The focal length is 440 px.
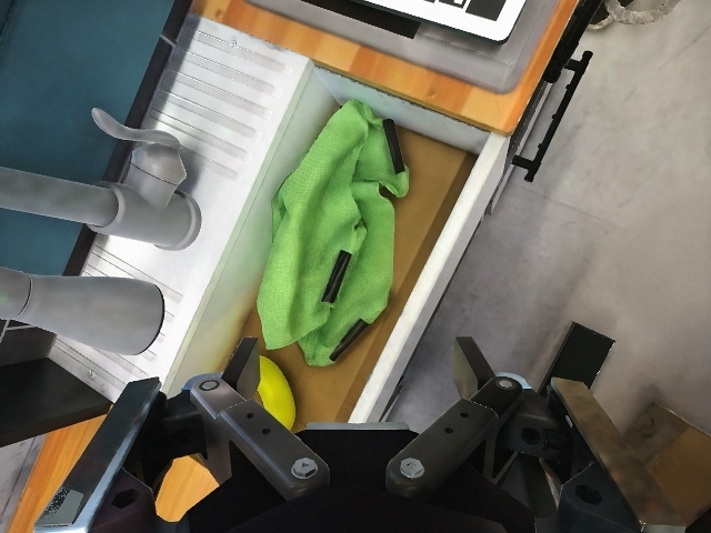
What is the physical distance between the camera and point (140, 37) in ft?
0.99

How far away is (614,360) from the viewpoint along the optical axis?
0.79 meters

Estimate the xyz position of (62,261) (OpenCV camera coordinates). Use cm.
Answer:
(-21.6, -0.4, 32.7)

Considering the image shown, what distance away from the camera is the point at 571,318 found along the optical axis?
2.647ft

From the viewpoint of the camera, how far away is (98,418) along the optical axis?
0.38 metres

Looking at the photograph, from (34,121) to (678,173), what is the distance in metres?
0.91

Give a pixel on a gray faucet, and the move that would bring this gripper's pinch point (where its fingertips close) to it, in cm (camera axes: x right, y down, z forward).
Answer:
(131, 325), offset (-10.3, -1.0, -0.5)

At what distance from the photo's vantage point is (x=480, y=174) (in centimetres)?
31.5

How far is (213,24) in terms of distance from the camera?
14.22 inches

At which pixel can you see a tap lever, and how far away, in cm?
(149,157), 30.1 cm

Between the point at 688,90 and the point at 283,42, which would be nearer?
the point at 283,42

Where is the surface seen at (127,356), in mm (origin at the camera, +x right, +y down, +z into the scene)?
(-193, 76, 374)

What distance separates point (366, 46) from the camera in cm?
32.7

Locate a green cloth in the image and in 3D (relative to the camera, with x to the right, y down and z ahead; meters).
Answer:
(332,202), at (-0.021, -0.058, 0.405)

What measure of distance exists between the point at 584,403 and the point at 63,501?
0.14 m

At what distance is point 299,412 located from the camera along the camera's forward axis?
423mm

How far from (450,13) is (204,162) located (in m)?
0.21

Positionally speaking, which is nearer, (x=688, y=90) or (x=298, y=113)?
(x=298, y=113)

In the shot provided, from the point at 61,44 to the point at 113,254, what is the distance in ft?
0.58

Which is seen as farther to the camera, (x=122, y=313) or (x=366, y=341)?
(x=366, y=341)
